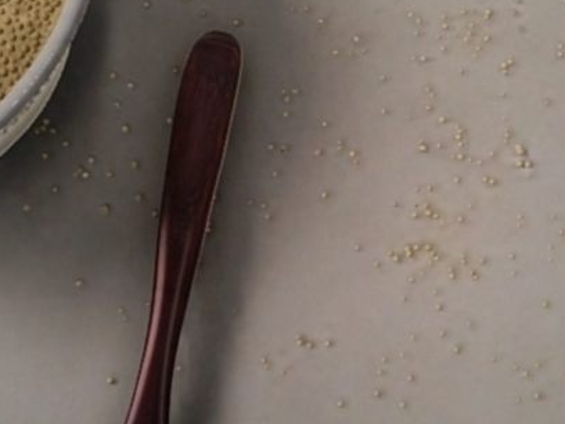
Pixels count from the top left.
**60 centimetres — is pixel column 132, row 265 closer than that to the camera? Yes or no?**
Yes.

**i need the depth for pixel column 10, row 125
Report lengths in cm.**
Pixel column 10, row 125 is at a depth of 24.0 centimetres.

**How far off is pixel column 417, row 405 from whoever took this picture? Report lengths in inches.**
The z-distance from the camera to pixel column 417, row 405 is 9.9 inches.

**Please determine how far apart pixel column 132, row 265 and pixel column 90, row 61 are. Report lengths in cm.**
distance from pixel column 132, row 265 to pixel column 90, row 61 is roughly 5.8 centimetres

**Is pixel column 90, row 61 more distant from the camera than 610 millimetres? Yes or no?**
No.

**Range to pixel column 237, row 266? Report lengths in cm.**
The distance between the lens and pixel column 237, row 266 is 26.6 centimetres.

